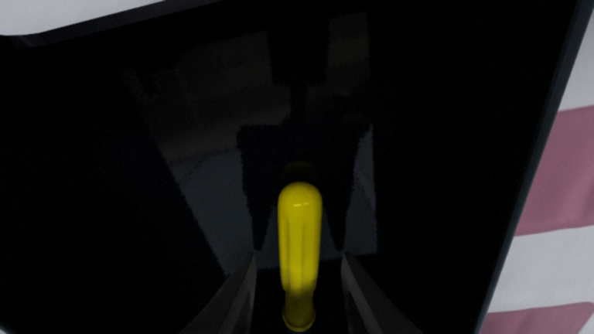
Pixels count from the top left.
### What distance is the yellow handled screwdriver at column 294, row 264 from the camera at? Measure in inches. Answer in JSON.
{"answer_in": 3.4}

### Point column 153, row 162 — depth? Measure in inches. Answer in JSON.
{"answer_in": 3.4}

### Please tell me the depth of point column 339, row 183 as seen from the camera. Measure in inches. Answer in JSON.
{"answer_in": 3.5}

### Need depth of point column 281, row 257 from the camera. Measure in inches. Answer in JSON.
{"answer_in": 3.6}

### Point column 414, row 116 is less than 6 inches from camera, true? Answer in JSON.
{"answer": true}

### Quick one: depth of point column 59, row 287? Measure in inches. Answer in JSON.
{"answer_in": 2.9}

### The yellow handled screwdriver at column 294, row 264 is how far from point column 281, row 257? Measure in inches. Answer in JSON.
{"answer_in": 0.3}

